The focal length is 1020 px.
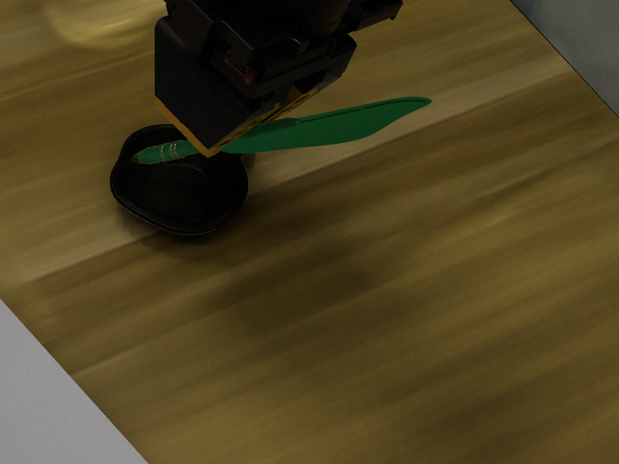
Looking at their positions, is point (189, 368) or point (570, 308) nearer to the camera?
point (189, 368)

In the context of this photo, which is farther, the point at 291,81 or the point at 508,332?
the point at 508,332

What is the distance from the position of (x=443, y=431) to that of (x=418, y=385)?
2.7 centimetres

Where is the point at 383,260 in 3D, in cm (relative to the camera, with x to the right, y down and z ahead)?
(4.0, 1.6, 55.7)

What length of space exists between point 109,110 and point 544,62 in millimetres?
281

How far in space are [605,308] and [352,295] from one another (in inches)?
5.49

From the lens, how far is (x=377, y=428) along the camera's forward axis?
498 mm

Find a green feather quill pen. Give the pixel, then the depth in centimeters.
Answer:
(379, 112), 40.6 centimeters

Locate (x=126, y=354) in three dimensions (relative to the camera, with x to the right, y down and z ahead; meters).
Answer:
(-0.091, 0.061, 0.505)

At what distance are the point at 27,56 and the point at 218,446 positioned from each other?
0.909 ft

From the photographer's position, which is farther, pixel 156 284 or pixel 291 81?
pixel 156 284

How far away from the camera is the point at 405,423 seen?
502mm

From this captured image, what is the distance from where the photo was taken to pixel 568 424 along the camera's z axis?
0.512m

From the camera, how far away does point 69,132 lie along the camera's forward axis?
0.584 m

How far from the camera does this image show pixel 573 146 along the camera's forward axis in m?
0.623

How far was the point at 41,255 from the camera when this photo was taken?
1.749 feet

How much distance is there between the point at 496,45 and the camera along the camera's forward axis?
2.191 ft

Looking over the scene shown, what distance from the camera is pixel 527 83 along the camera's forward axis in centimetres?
65.1
